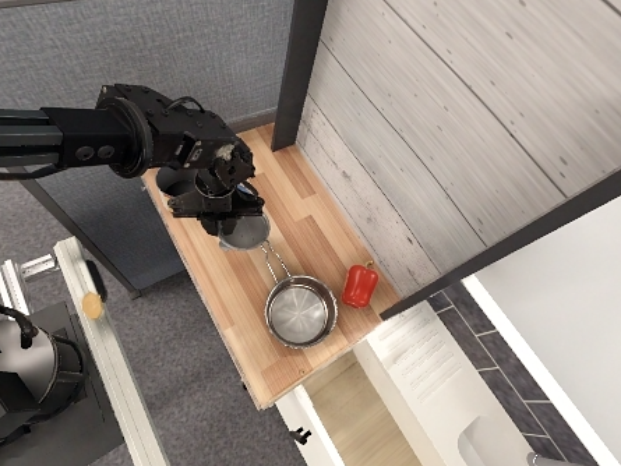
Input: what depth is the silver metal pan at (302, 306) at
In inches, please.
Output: 19.2 inches.
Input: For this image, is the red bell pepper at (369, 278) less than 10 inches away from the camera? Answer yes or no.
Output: No.
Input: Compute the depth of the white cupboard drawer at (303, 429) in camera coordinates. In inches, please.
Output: 25.8 inches.
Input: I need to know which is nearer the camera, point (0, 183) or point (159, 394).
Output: Point (159, 394).
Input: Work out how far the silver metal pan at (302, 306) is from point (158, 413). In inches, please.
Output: 26.7 inches.
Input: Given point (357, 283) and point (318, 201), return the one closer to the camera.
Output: Point (357, 283).
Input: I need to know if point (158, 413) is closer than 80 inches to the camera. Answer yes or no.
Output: Yes.
